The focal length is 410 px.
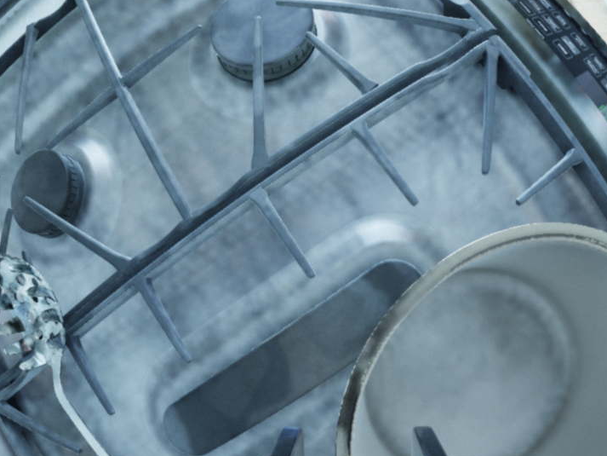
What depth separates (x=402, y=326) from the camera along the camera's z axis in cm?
23.2

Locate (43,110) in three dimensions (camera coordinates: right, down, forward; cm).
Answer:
(-28.2, -12.3, 37.0)

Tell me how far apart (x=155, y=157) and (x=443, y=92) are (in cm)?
23.9

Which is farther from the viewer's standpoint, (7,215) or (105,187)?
(105,187)

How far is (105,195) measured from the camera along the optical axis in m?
0.34

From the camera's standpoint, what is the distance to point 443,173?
0.32 m

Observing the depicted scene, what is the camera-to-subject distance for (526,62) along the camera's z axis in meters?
0.27

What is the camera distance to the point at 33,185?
1.049ft

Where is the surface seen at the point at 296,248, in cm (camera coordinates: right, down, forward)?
(-0.4, 1.2, 24.9)

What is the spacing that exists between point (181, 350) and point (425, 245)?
194mm

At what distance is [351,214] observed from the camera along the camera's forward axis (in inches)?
12.78

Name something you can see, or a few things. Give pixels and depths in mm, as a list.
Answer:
- spaghetti server [6,300]: 252 mm

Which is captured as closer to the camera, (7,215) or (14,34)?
(7,215)

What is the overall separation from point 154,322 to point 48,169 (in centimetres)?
16.7

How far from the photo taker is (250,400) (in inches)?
10.87

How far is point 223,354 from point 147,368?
0.08m

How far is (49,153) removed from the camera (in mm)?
322

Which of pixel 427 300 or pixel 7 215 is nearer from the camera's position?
pixel 427 300
